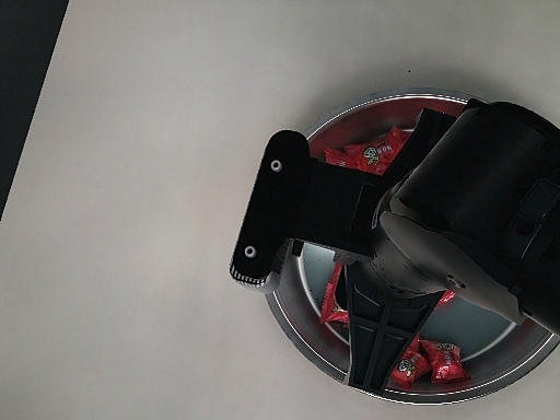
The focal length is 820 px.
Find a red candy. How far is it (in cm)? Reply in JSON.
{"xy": [451, 372], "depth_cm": 55.5}
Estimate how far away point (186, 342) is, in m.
0.601
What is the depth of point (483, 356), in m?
0.573
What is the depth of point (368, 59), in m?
0.662
